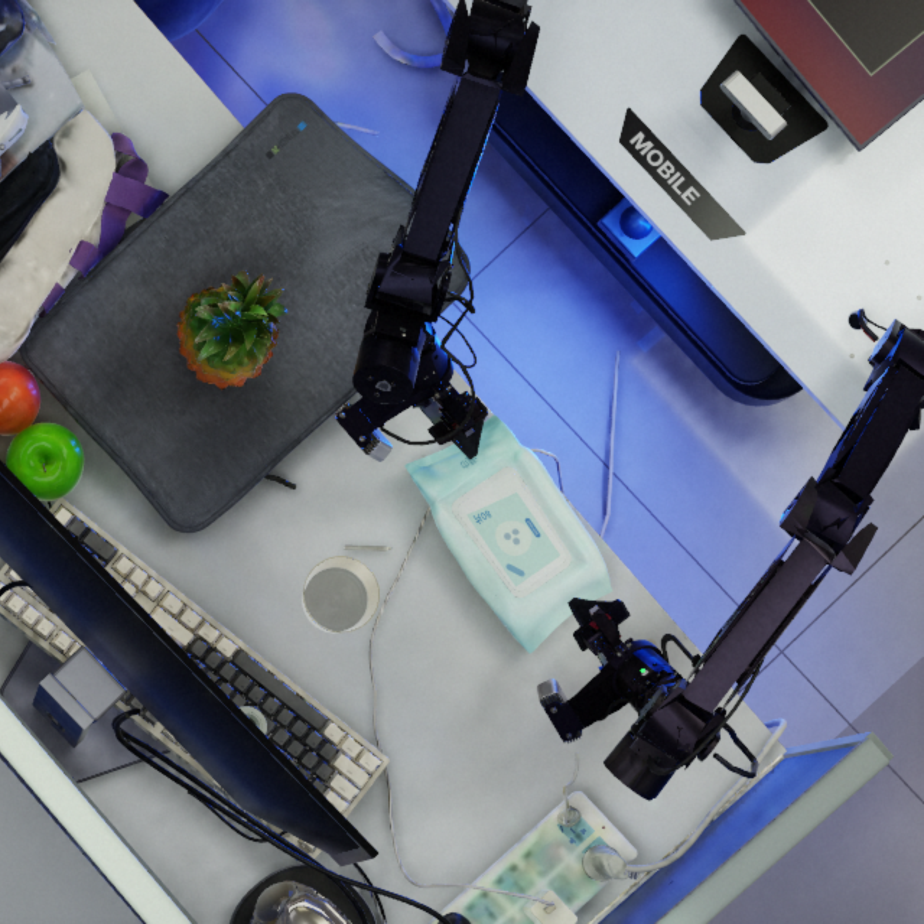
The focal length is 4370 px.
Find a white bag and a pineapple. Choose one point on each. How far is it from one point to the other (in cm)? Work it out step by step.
White bag: pixel (90, 202), depth ≈ 459.9 cm
Pineapple: pixel (238, 325), depth ≈ 448.4 cm
Offset in the image plane ≈ 20.4 cm
Depth offset = 459.9 − 448.4 = 11.5 cm
Straight-line distance = √(offset in the image plane² + depth offset²) = √(20.4² + 11.5²) = 23.4 cm
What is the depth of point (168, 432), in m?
4.59
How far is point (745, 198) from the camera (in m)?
4.67
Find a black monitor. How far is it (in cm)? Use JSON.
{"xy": [188, 711], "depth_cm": 414.2}
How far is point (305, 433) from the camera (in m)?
4.61
